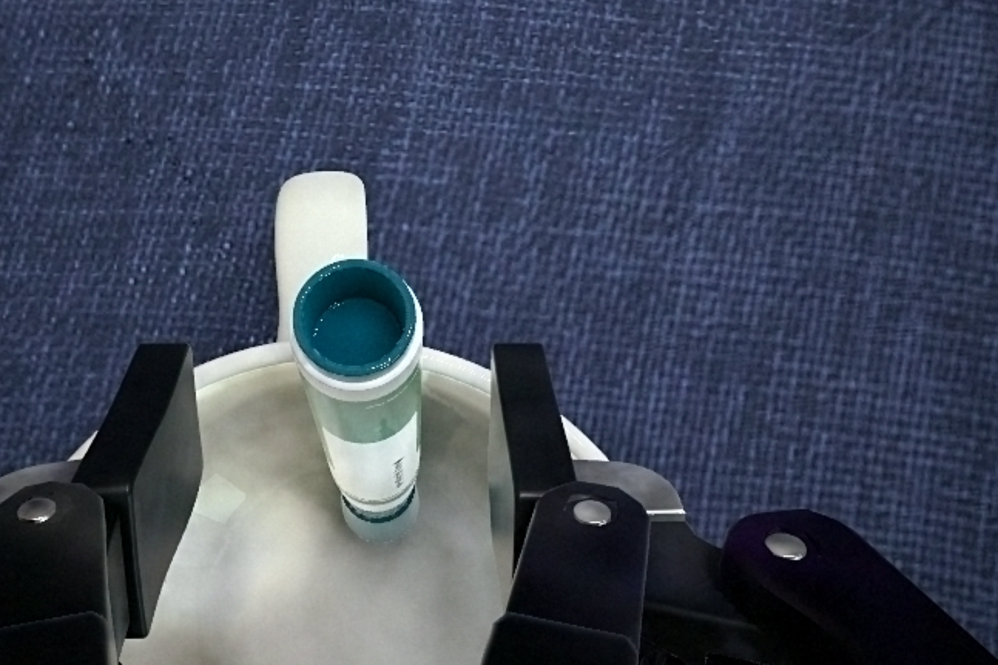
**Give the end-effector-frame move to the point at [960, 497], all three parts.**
right by 14.3 centimetres / down by 7.8 centimetres / forward by 8.6 centimetres

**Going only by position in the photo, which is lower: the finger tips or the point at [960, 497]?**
the point at [960, 497]

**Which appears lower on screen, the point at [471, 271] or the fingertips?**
the fingertips

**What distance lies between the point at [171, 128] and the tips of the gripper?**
13.9 centimetres

